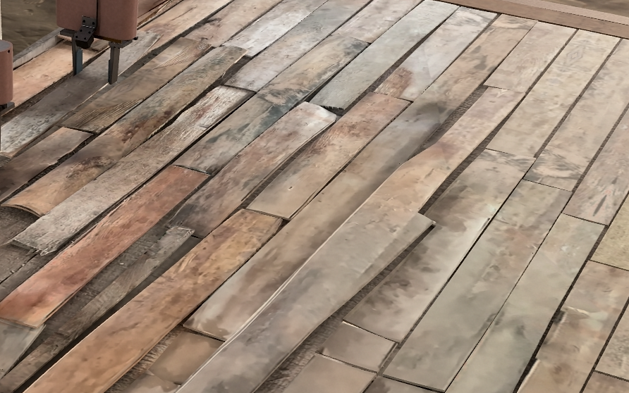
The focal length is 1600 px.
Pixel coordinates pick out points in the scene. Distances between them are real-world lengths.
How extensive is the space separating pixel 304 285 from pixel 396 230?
0.740 feet

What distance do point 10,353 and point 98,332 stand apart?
0.379ft

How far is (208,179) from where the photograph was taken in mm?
2526

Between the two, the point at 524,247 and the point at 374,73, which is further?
the point at 374,73

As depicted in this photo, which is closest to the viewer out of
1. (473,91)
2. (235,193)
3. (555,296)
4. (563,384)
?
(563,384)

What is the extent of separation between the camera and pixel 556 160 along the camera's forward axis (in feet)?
8.76

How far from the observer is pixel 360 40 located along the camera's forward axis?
3084 mm

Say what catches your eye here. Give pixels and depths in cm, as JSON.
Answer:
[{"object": "weathered wooden plank", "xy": [287, 133], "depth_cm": 268.1}, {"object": "reddish brown plank", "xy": [120, 227], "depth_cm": 236.2}]

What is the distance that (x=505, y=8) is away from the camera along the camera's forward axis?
329.4 centimetres

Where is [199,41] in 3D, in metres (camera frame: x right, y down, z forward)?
(-0.217, -0.293, 3.024)

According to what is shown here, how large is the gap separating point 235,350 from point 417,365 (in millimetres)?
238

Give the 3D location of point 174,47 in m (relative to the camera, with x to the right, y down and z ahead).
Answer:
(-0.262, -0.279, 2.996)

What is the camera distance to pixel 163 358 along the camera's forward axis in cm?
207.4

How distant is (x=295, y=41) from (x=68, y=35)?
20.18 inches

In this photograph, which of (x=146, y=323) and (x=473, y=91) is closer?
(x=146, y=323)

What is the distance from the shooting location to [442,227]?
2.42m

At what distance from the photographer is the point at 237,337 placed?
209.2 cm

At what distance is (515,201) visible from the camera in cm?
252.9
